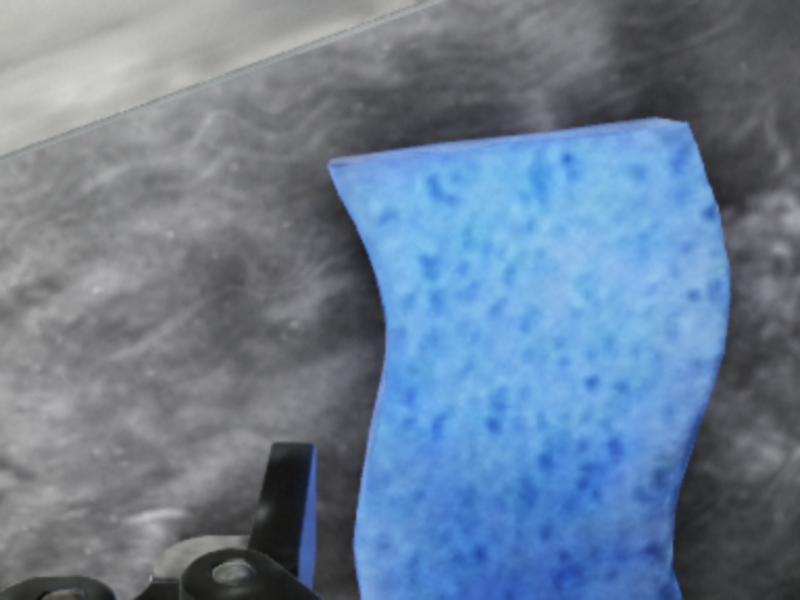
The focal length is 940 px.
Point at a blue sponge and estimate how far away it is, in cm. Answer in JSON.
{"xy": [542, 344], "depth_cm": 19.0}
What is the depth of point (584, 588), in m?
0.203
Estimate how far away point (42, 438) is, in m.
0.226
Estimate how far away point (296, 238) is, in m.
0.211
